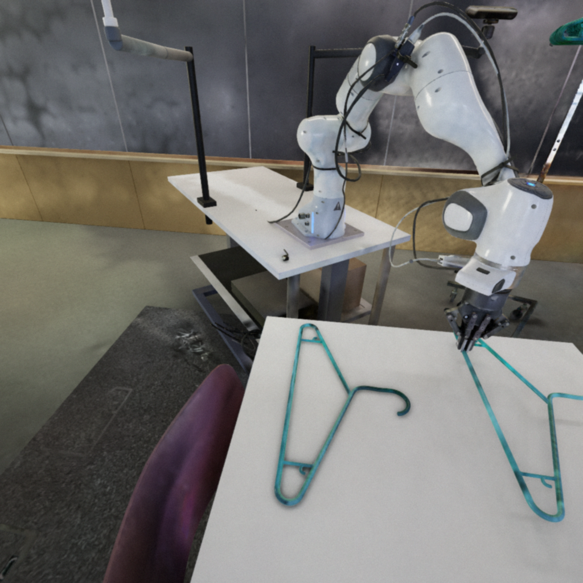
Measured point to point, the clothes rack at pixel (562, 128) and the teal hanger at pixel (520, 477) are 174.9 cm apart.
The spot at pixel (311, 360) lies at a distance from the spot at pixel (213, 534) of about 36.3 cm.
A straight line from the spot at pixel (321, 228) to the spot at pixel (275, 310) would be 43.2 cm long.
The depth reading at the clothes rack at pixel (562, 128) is 154.3 cm.
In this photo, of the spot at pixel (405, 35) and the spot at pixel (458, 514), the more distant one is the spot at pixel (405, 35).
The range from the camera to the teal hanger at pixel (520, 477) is 48.1 cm.
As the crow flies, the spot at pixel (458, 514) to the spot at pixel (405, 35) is 84.6 cm.
